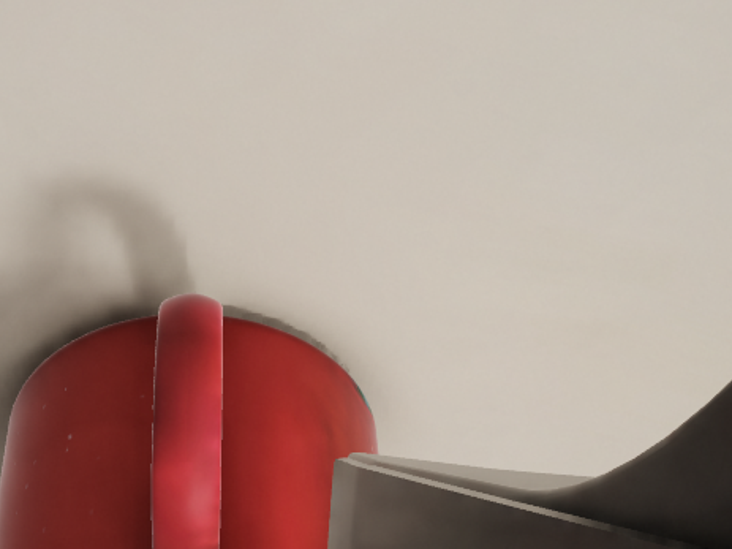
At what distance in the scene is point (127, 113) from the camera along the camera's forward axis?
252 mm

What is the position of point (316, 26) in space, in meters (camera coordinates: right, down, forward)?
(-0.008, -0.041, 0.242)

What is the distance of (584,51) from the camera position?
25.0 centimetres

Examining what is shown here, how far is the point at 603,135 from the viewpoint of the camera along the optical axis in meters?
0.26

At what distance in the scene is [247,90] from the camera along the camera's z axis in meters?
0.25

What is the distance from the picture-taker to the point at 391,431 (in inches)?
12.56

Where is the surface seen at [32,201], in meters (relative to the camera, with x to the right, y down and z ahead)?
(-0.061, -0.013, 0.265)

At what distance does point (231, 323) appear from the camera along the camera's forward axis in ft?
0.93

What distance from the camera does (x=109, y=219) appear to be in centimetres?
27.0

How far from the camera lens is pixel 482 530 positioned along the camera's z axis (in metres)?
0.07

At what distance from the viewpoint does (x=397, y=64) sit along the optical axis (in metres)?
0.25

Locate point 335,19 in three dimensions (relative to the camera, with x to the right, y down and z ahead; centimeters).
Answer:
(-0.5, -4.1, 24.2)

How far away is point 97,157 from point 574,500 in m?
0.21
